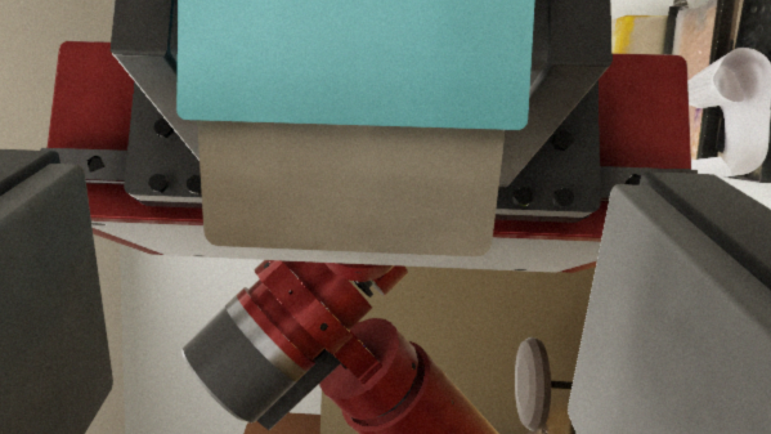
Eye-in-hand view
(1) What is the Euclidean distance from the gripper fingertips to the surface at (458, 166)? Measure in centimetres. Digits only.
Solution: 2.2
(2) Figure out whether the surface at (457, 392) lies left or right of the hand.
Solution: right
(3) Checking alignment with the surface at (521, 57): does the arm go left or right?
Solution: right
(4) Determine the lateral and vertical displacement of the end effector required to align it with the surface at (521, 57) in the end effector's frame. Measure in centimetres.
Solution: right by 1.9, up by 2.2
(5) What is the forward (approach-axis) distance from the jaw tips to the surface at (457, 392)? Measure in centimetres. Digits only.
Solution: 27.2
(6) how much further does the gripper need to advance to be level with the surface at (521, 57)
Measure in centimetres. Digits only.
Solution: 1.5
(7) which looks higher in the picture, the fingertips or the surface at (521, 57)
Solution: the surface at (521, 57)
